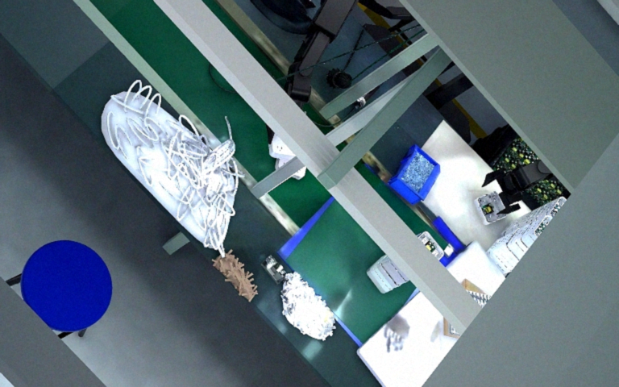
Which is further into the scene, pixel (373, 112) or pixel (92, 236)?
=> pixel (92, 236)
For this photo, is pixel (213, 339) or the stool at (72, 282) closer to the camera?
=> stool at (72, 282)
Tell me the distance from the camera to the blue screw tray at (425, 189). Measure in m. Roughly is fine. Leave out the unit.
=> 4.3
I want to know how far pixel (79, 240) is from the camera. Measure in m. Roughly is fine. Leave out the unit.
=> 4.6
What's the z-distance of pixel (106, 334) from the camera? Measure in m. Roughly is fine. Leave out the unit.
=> 4.5
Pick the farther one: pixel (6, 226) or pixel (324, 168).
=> pixel (6, 226)
